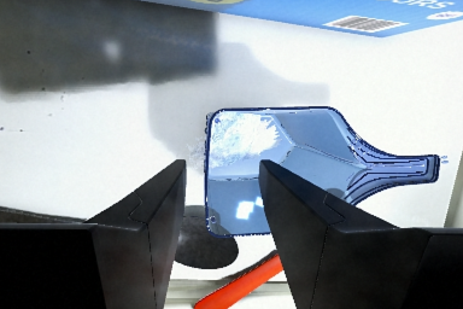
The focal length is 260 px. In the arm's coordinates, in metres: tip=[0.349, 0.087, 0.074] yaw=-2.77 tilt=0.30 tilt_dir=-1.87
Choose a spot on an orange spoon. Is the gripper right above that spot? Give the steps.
Orange spoon: at (221, 299)
Going straight down, the gripper lands at: (206, 153)
Gap right in the image: about 0.022 m
Gap up in the image: about -0.133 m
Image right, in the arm's axes = (cos(yaw), sin(yaw)) = (cos(-2.77), sin(-2.77)) = (-0.932, -0.363)
Image up, in the arm's axes = (-sin(yaw), cos(yaw)) = (0.363, -0.932)
Move = gap right * image right + gap up * image up = 0.022 * (-0.932, -0.363) + (-0.133) * (0.363, -0.932) = (-0.069, 0.116) m
Target = tip + move = (0.349, 0.087) + (-0.069, 0.116) = (0.280, 0.203) m
Length of the move = sqrt((-0.069)^2 + 0.116^2) = 0.135 m
Lined up (within 0.02 m)? 0.135 >= 0.02, so no
